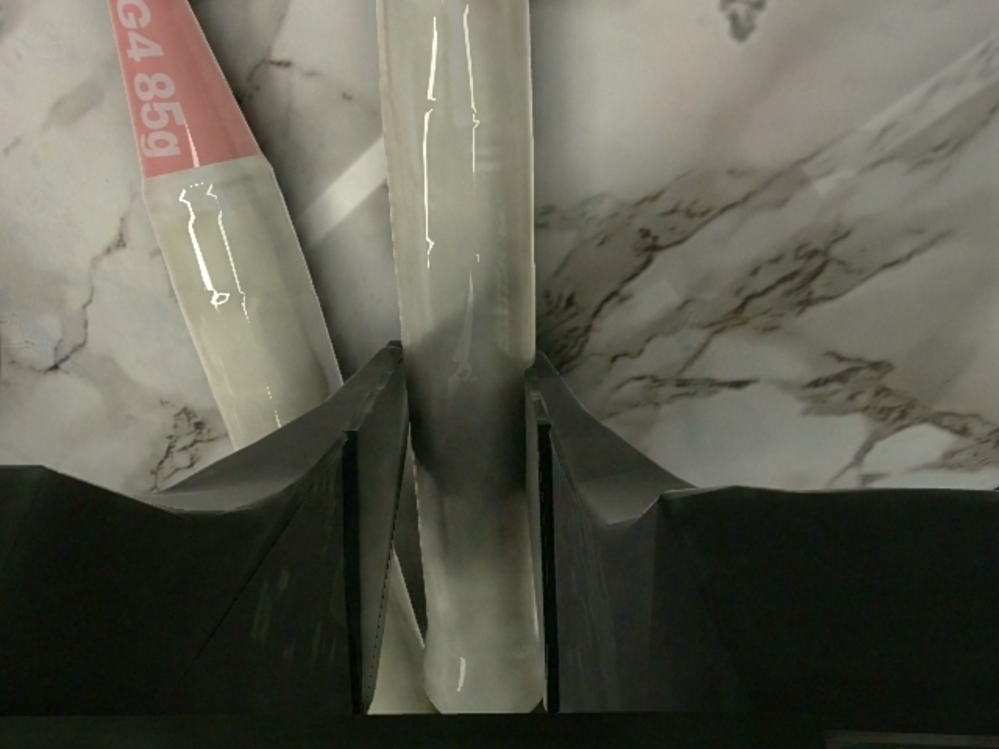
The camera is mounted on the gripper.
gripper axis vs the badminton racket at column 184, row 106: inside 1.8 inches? no
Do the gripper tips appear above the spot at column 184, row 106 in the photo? no
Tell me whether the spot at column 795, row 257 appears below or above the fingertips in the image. above
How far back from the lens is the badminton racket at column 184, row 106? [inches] about 4.9 inches
